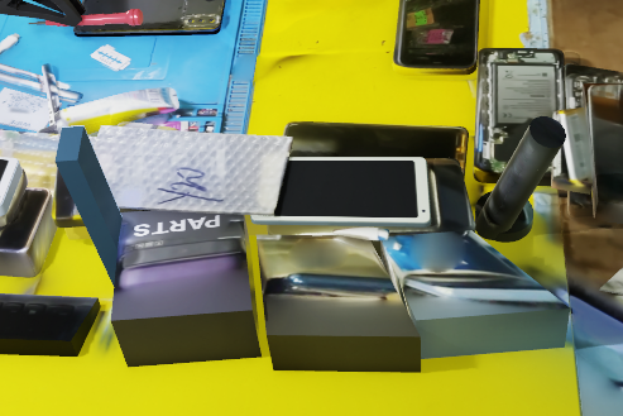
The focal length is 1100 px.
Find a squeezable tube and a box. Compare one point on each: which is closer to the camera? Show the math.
Squeezable tube: at (134, 109), depth: about 109.0 cm
Box: at (344, 325), depth: about 85.4 cm
Comparison: 85.4 < 109.0
Answer: box
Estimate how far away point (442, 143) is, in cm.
104.3
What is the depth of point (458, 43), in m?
1.138
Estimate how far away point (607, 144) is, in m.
0.987
